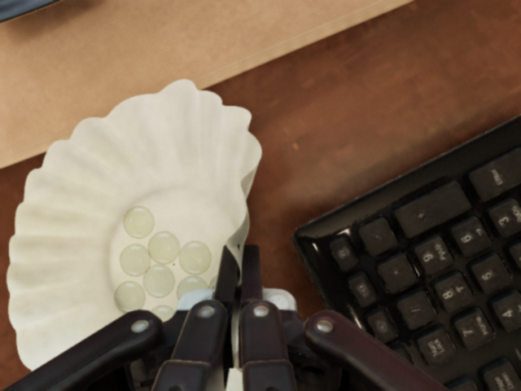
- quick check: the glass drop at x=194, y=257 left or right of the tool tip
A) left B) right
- A)
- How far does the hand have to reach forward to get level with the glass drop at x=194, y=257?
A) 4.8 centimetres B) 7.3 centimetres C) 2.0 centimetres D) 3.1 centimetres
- D)
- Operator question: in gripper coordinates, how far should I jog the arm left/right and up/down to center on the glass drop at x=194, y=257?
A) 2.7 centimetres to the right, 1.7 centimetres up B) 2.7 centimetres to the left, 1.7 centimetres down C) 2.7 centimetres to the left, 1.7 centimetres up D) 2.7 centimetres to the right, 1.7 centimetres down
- B)
